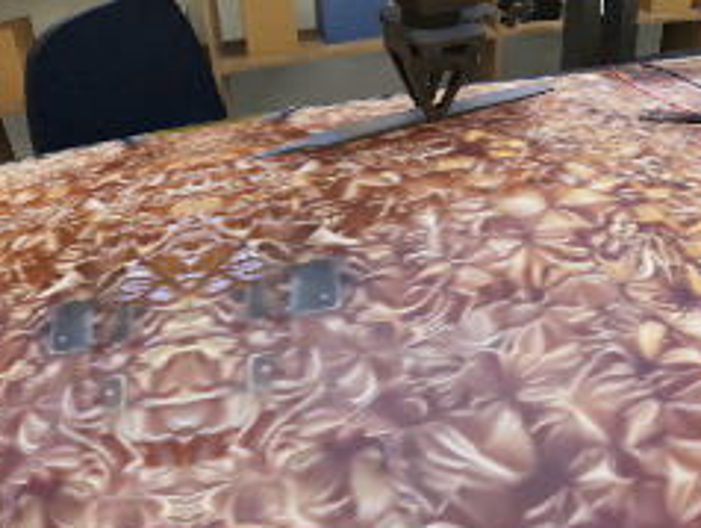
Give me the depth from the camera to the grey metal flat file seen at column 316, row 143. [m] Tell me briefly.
Close to 0.53 m.
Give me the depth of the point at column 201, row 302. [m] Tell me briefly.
Close to 0.41 m.
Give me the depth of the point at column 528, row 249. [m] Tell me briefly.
Close to 0.41 m.
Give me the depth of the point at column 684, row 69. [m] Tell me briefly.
Close to 0.64 m.
